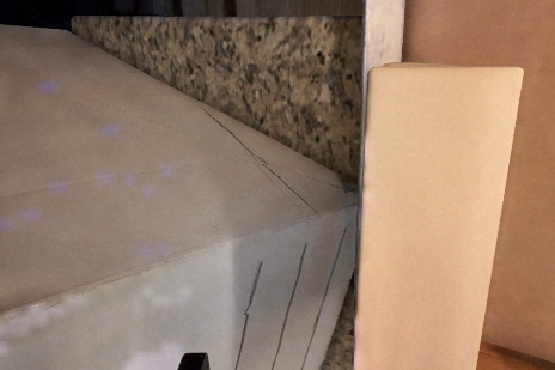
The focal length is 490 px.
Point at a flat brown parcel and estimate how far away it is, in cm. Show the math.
Position in the image: (446, 163)
Edges: (355, 297), (484, 314)
Apparent span = sqrt((484 - 355)^2 + (314 - 297)^2) = 130 px
True span: about 2.5 cm
Depth = focal length * true span / apparent span = 490 * 2.5 / 130 = 9.4 cm
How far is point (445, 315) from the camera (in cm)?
9.8
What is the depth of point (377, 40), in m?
0.279
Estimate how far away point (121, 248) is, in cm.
20.8
